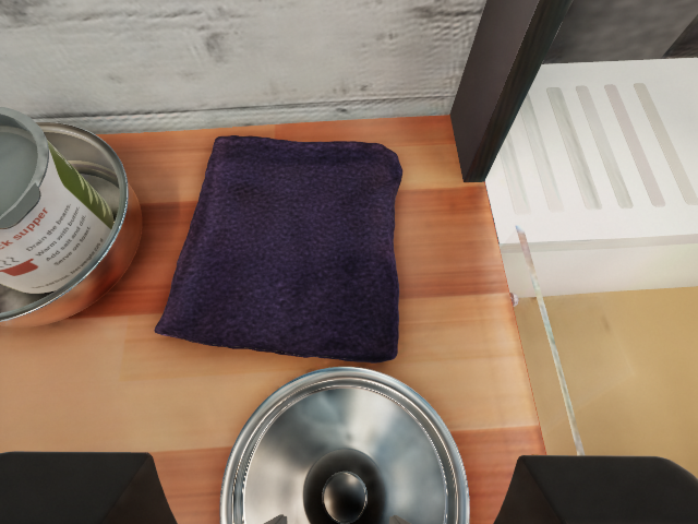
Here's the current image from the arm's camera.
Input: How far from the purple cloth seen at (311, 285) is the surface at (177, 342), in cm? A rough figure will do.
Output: 7
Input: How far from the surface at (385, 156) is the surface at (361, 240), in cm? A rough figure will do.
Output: 5
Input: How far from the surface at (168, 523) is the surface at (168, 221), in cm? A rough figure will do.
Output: 18
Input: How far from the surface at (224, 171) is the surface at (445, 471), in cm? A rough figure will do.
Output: 17
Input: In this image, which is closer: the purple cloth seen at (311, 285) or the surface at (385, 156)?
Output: purple cloth seen at (311, 285)
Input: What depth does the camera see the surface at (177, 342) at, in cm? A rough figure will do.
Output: 18
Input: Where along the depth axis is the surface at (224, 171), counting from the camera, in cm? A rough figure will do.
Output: 21
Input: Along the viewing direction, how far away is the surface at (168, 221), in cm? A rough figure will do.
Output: 21
